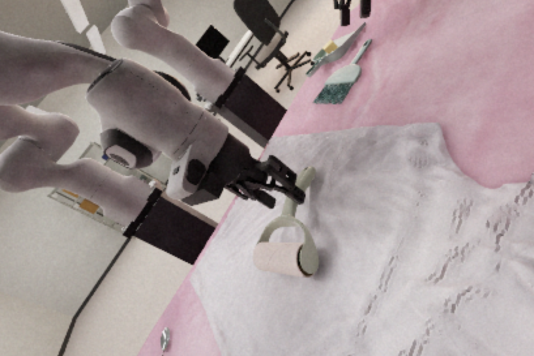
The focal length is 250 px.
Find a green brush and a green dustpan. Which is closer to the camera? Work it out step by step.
Green brush: at (337, 80), depth ≈ 61.6 cm
Green dustpan: at (325, 59), depth ≈ 72.2 cm
Comparison: 61.6 < 72.2
Closer: green brush
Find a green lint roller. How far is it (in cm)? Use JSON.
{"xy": [303, 265], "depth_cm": 32.8}
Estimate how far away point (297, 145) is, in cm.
59.8
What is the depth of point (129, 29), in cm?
70.1
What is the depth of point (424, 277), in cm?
24.0
